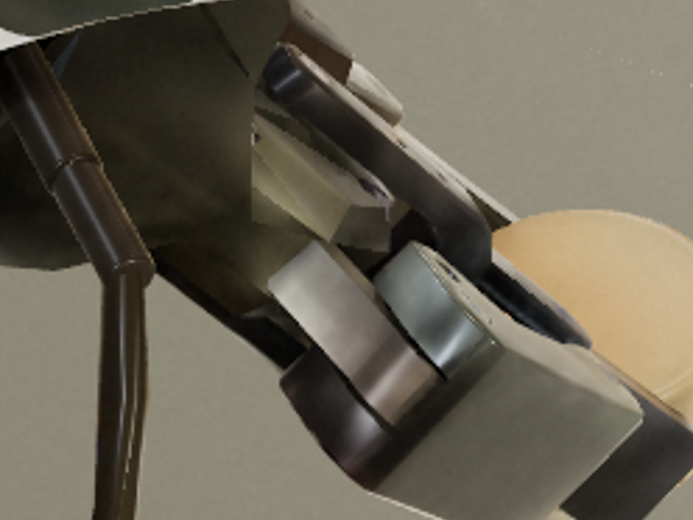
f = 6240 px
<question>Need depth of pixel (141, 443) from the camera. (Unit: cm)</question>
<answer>approximately 75.1 centimetres</answer>
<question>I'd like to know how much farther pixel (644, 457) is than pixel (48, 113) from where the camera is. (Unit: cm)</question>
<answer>approximately 13.0 centimetres</answer>
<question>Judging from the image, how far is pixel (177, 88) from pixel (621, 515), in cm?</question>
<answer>approximately 13.5 centimetres</answer>
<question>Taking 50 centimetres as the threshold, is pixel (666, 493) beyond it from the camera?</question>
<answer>yes</answer>
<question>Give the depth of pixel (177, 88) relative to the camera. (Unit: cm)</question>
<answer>approximately 80.1 centimetres</answer>
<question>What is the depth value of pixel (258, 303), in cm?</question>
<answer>approximately 82.3 centimetres</answer>
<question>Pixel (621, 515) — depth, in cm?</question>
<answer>approximately 90.5 centimetres</answer>
